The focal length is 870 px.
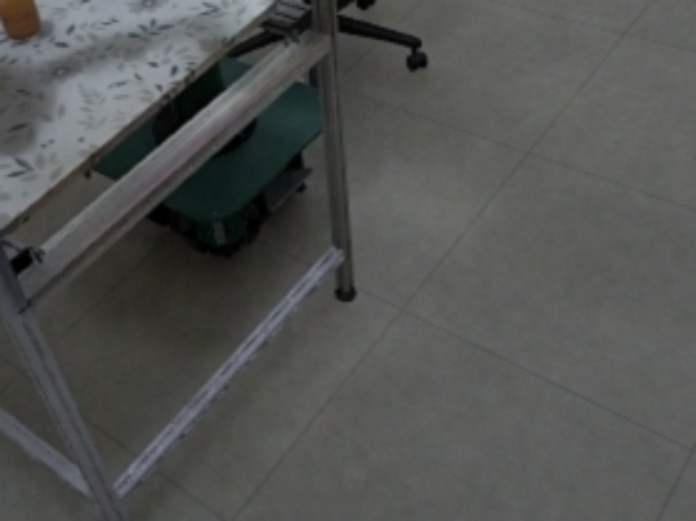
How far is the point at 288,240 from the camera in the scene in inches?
82.36

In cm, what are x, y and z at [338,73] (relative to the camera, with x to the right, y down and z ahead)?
(-2.1, -33.1, 152.2)

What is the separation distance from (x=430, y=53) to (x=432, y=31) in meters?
0.118

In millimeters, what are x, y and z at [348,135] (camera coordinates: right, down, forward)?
(-6, -339, 2345)

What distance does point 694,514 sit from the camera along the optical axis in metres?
1.617

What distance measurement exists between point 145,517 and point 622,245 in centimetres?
118.6

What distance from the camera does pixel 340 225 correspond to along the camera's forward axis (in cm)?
178.4

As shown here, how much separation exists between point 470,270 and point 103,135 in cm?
102.3

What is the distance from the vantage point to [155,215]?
1.938 meters

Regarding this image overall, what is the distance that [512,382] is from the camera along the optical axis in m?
1.805

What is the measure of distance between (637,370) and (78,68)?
3.991ft

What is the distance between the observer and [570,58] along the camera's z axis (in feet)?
8.275

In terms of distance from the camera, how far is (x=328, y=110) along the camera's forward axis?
1.584 meters

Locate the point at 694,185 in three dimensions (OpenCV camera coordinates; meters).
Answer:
(0.794, -0.181, 2.158)

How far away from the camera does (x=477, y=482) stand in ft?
5.455

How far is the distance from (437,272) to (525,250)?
20.6 centimetres

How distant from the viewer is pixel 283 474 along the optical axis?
5.505ft

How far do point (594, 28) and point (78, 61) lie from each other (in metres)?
1.741
